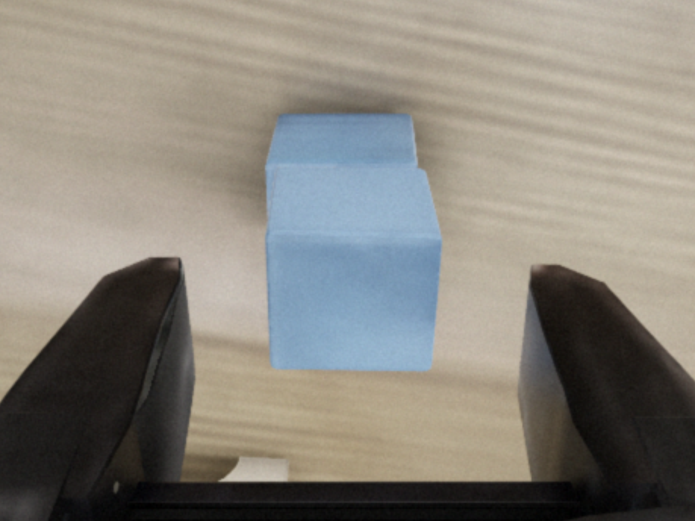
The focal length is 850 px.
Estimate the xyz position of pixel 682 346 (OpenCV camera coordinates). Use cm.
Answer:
(8.5, 2.2, 21.6)

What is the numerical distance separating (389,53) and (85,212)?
0.080 m

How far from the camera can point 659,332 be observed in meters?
0.214

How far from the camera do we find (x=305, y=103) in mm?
184

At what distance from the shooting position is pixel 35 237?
0.201 meters

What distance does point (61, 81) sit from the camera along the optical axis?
18.2cm

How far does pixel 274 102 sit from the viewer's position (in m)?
0.184

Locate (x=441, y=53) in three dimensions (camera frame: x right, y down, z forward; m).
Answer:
(0.020, -0.044, 0.178)

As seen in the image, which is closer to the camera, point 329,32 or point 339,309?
point 339,309

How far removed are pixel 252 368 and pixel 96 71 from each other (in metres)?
0.084

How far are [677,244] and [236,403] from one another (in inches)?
4.67

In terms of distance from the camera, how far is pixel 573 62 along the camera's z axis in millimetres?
179

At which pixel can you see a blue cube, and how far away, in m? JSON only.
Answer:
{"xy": [359, 305], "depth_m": 0.146}

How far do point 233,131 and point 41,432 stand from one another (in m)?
0.105

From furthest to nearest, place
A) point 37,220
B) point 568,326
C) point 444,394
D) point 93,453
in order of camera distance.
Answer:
1. point 444,394
2. point 37,220
3. point 568,326
4. point 93,453

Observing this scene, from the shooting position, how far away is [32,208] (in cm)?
19.7

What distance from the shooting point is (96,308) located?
11.6 centimetres

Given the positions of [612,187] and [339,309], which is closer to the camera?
[339,309]
